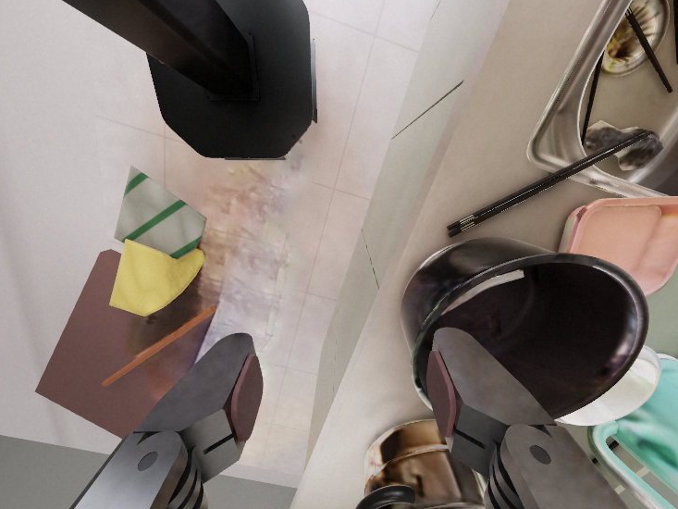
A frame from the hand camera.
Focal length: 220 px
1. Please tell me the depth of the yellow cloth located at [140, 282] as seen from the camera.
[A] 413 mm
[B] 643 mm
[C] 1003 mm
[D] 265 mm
C
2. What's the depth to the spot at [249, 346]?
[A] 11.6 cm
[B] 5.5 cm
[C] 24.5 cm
A
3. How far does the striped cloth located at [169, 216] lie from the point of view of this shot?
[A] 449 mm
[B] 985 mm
B
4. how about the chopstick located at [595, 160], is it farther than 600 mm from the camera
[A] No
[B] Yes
A
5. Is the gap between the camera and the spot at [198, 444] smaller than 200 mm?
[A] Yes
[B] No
A
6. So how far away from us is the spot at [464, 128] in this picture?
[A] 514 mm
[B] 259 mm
B
